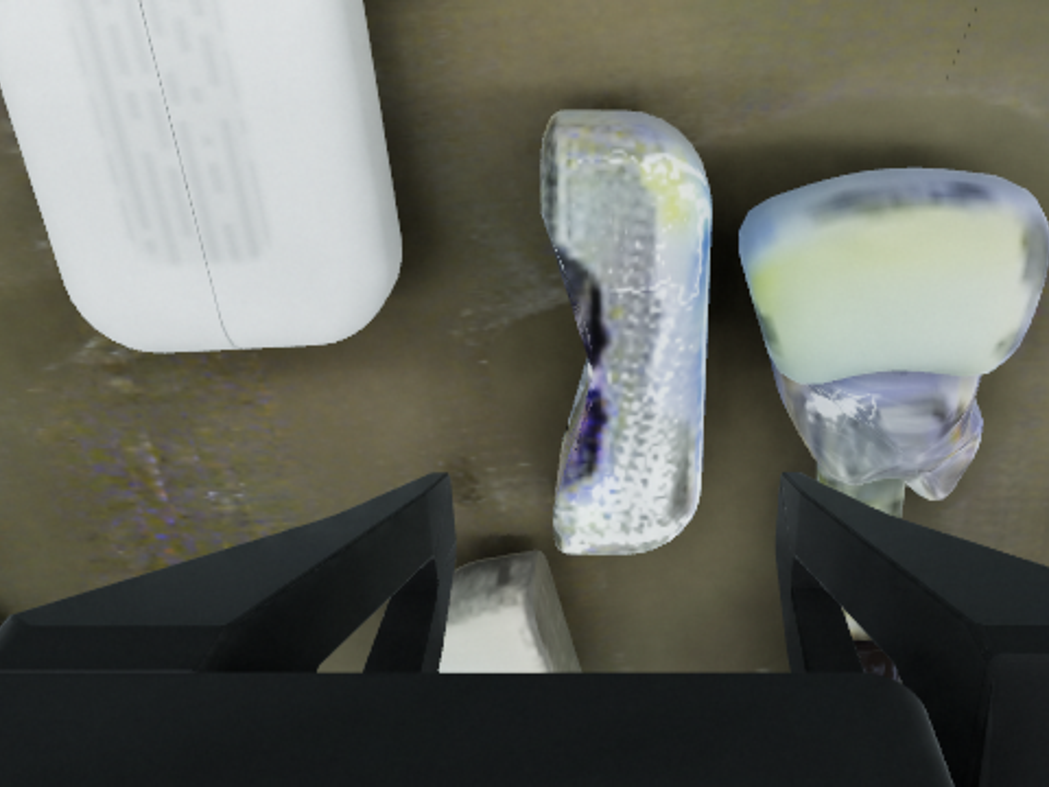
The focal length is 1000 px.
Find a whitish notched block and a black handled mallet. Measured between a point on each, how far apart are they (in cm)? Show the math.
Whitish notched block: at (621, 202), depth ≈ 17.4 cm
Black handled mallet: at (846, 259), depth ≈ 17.5 cm
Difference in the image plane ≈ 4.1 cm
Depth difference = 17.5 - 17.4 = 0.1 cm
Distance = sqrt(difference in the image plane^2 + depth difference^2) = sqrt(4.1^2 + 0.1^2) = 4.1 cm
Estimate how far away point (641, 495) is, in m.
0.20
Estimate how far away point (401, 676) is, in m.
0.07
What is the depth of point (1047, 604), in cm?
8.0
